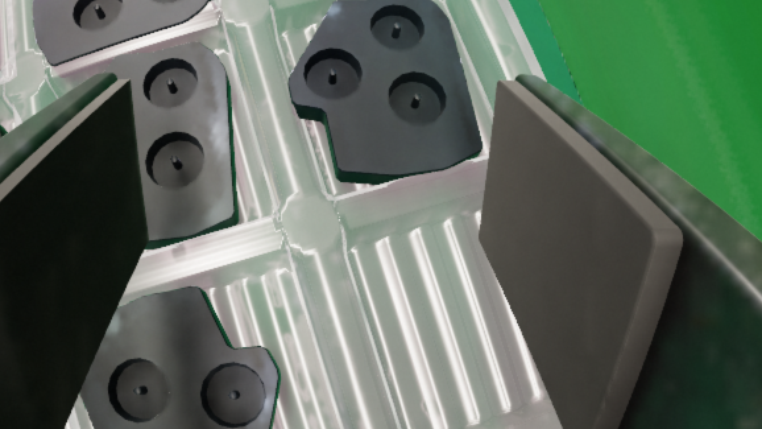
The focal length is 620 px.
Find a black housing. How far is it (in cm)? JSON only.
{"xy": [375, 124], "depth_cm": 13.4}
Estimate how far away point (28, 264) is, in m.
0.06
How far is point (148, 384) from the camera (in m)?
0.12
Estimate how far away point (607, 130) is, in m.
0.07
